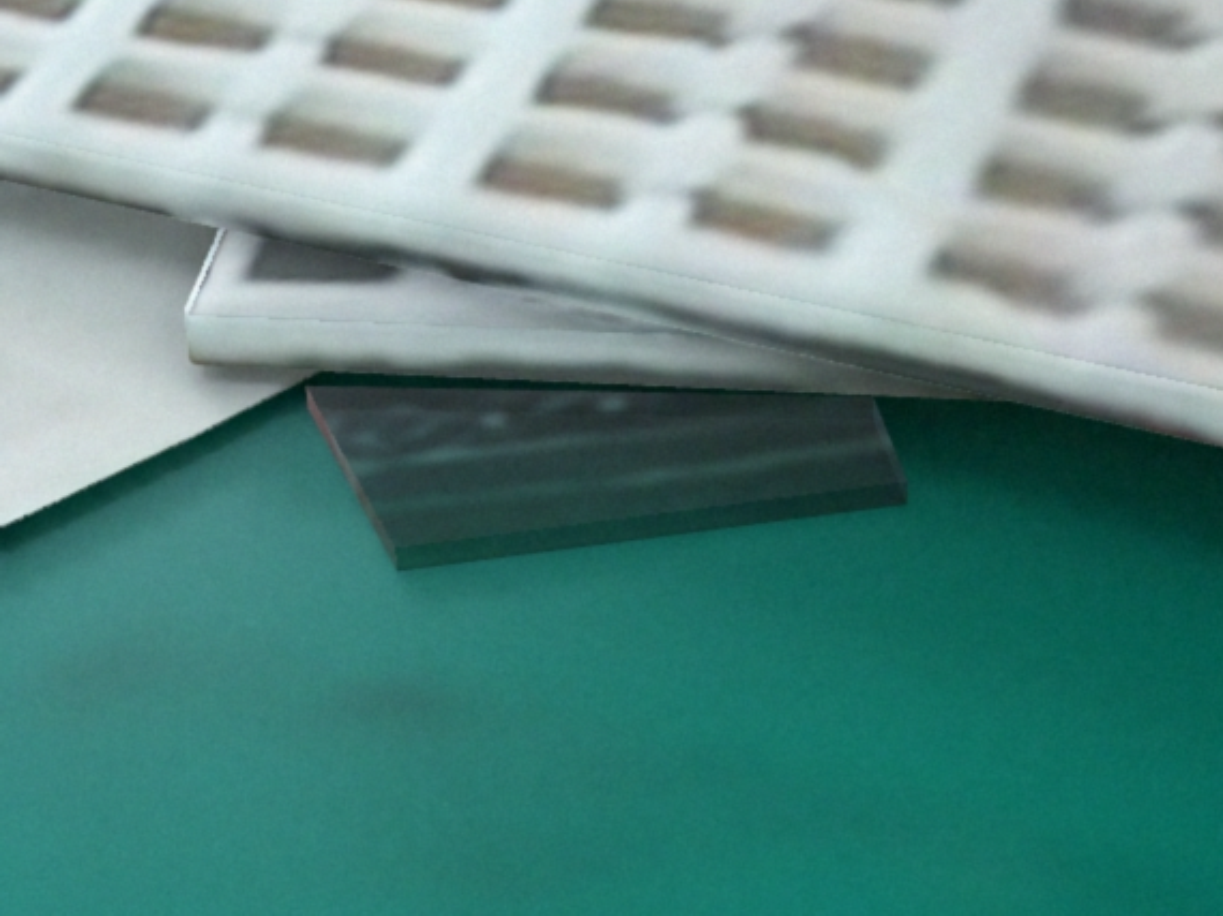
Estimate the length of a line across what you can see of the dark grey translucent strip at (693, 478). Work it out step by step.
Actual span ~ 9.7 cm
Edges: (347, 478), (907, 478)
Span in the image = 907 - 347 = 560 px
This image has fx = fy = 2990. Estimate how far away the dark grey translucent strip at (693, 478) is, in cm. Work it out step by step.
Distance = focal length * actual span / span in the image = 2990 * 9.7 / 560 = 51.8 cm
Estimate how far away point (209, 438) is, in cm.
53.8
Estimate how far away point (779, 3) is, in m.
0.559
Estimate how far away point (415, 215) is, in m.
0.532
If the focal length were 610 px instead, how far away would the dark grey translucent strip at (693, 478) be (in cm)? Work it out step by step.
Distance = focal length * actual span / span in the image = 610 * 9.7 / 560 = 10.6 cm
